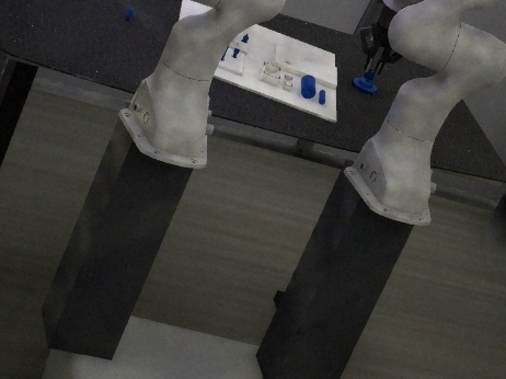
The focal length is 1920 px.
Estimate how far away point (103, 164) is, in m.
3.90
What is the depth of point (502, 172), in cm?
430.2
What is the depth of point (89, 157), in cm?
529.3
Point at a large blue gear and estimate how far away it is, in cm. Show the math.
Position in the image: (359, 85)
Endpoints: (352, 79), (376, 91)
Apparent size = √((376 − 352)² + (91 − 79)²) = 27 px
True size ≈ 6.2 cm
Distance = focal length × true size ÷ apparent size = 1920 × 6.2 ÷ 27 = 440.9 cm
